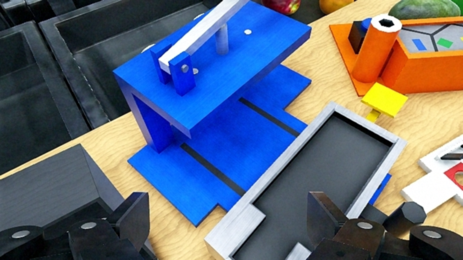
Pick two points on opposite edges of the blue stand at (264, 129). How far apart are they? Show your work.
True size ≈ 30.0 cm
Edges: (139, 150), (401, 107)
Size in pixels = √((401 - 139)² + (150 - 107)²) = 266 px
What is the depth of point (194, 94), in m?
0.238
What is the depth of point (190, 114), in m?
0.226
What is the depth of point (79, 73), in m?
0.475
